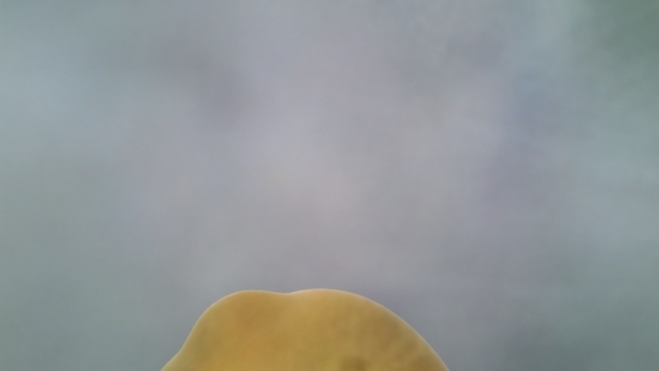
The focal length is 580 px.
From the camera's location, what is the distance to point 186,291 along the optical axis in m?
0.153

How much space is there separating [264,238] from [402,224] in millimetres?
39

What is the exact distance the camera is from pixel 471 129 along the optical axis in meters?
0.169

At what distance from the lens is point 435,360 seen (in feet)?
0.307

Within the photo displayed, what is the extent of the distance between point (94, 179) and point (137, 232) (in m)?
0.017

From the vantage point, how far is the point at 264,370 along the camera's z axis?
8.0 cm

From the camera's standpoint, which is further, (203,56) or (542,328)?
(542,328)

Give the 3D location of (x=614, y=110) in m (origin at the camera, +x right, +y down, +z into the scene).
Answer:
(0.088, -0.023, 0.180)

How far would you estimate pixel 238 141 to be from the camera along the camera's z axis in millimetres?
154

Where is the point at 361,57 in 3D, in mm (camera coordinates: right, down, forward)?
(9, -35, 160)

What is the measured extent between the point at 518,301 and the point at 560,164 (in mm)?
43

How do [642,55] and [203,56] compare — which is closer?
[203,56]

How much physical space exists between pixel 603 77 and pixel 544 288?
6.7cm

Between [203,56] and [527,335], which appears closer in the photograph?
[203,56]

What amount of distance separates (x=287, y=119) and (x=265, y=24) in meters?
0.026

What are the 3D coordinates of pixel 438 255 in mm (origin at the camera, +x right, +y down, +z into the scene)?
(32, 20, 169)

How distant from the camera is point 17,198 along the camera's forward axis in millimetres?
142

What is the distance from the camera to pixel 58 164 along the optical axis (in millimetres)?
144

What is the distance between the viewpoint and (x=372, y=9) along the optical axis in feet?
0.527

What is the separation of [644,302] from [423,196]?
8.4cm

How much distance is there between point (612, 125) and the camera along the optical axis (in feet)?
0.591
